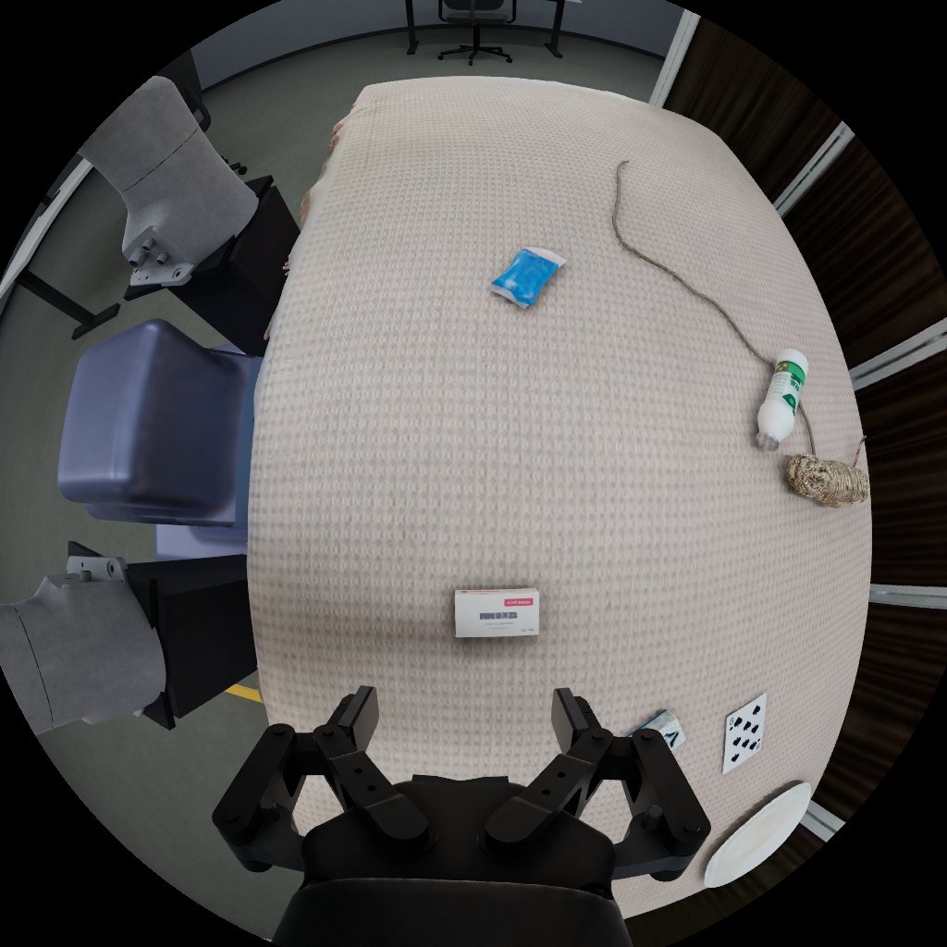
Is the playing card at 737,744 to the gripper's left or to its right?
right
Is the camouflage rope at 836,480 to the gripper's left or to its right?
right
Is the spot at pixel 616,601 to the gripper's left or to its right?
right
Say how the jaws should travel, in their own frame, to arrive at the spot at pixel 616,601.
11.0 cm right; 2.2 cm up; 8.3 cm forward
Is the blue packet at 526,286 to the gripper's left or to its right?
right
